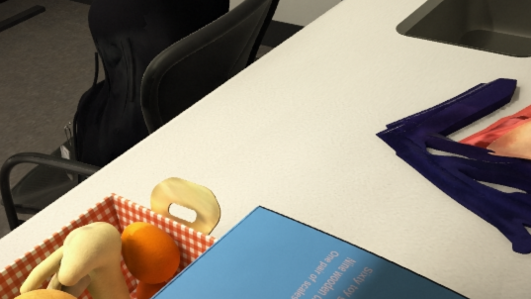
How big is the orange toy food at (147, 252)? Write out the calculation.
Actual span ≈ 6.0 cm
Opposite edges: (124, 229), (171, 276)
Span in the image = sqrt((171 - 124)^2 + (276 - 229)^2) = 66 px
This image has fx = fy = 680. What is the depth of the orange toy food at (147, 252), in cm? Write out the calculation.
Depth = focal length * actual span / span in the image = 680 * 6.0 / 66 = 61.8 cm
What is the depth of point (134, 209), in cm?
66.1
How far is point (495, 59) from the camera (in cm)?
104.0
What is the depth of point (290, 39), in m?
1.170
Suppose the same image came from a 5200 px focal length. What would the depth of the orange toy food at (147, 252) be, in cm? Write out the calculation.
Depth = focal length * actual span / span in the image = 5200 * 6.0 / 66 = 472.7 cm
